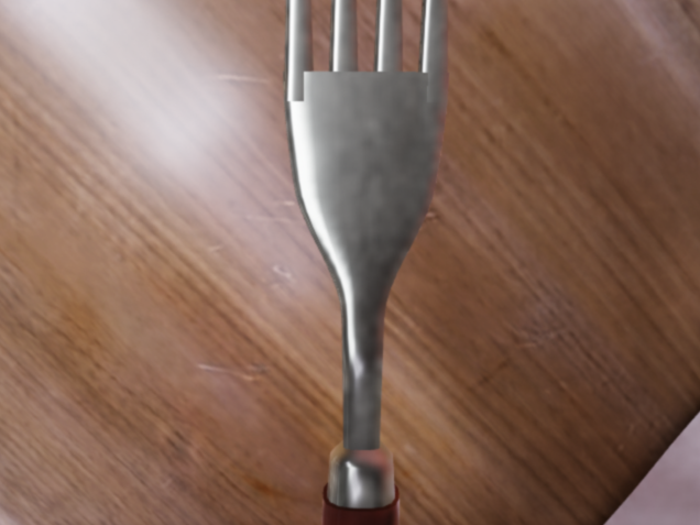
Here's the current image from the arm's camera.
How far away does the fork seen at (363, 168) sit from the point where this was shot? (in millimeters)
103
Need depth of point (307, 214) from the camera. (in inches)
4.1
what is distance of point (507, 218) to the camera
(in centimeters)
24.8
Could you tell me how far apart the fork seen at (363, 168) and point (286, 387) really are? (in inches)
6.8
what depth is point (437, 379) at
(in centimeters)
26.2
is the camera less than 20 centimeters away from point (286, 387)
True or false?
False
